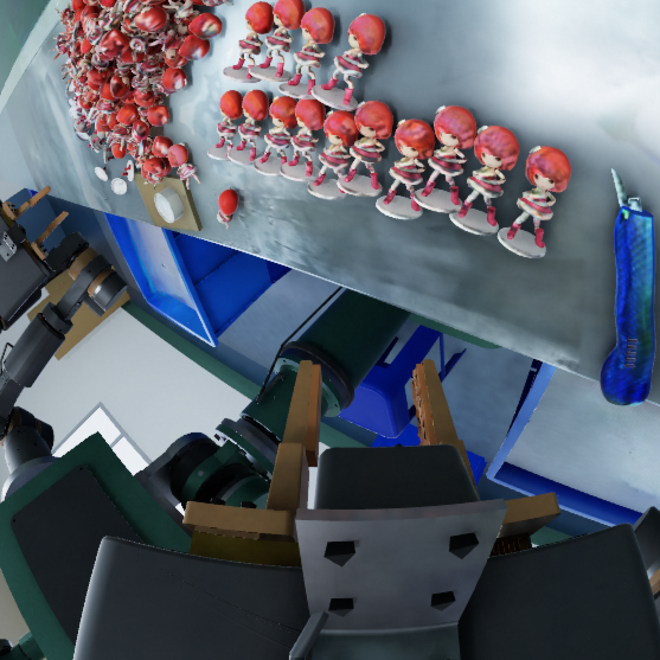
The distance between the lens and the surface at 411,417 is 110 cm.
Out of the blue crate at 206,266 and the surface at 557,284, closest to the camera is the surface at 557,284.
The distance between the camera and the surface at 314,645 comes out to 5 cm.
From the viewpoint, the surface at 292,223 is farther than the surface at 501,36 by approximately 16 cm.
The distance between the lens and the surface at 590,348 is 18 cm.
